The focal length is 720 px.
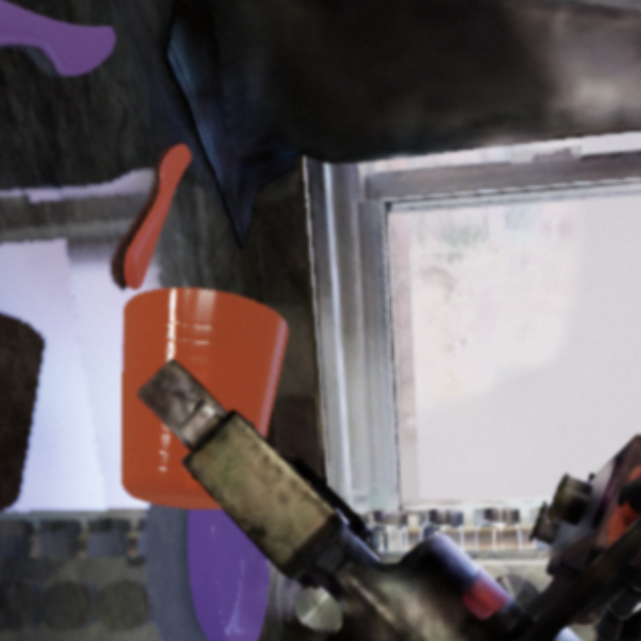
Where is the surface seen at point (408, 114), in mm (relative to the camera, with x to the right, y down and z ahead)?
(71, -161, 606)

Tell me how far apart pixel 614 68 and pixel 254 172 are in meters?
0.31

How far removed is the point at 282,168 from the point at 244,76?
10.6 cm

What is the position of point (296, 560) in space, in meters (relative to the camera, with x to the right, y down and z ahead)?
(-0.008, 0.077, 0.222)

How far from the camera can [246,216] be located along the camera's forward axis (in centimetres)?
68.7

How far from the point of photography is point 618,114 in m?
0.63

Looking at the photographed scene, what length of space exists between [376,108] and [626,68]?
209mm

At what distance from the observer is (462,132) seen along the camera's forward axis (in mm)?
619

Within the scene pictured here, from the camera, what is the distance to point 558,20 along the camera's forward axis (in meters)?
0.62

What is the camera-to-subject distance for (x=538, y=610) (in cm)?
26.9

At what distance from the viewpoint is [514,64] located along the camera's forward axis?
61.4 cm

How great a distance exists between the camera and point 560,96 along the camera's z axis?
0.62 m

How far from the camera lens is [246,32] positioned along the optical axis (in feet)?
1.92

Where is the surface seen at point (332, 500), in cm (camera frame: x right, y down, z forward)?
(0.5, 7.1, 27.3)

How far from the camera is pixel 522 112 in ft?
2.04

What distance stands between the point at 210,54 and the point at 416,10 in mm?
165

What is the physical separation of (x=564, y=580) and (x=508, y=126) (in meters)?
0.43

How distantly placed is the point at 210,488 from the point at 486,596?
10.7 centimetres
